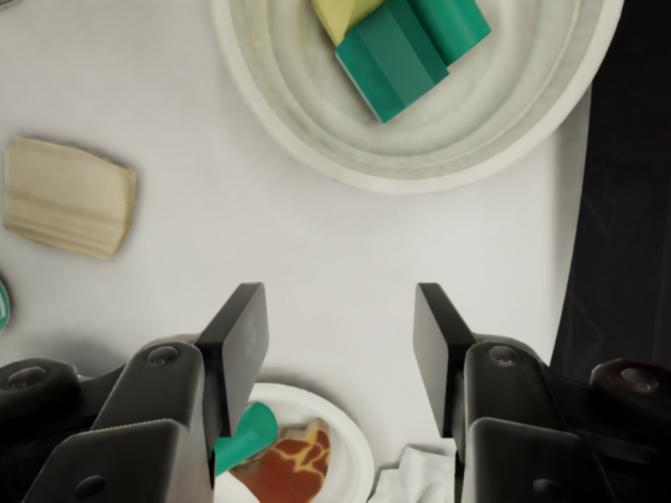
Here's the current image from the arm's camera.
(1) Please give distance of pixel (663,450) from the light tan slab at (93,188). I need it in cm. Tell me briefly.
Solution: 25.7 centimetres
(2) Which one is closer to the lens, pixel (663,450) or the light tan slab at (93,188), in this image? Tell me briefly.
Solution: It's pixel (663,450).
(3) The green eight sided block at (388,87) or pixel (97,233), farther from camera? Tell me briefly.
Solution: That's pixel (97,233).
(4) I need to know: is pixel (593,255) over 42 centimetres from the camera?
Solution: Yes.
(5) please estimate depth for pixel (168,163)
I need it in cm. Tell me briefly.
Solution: Roughly 21.7 centimetres from the viewpoint.
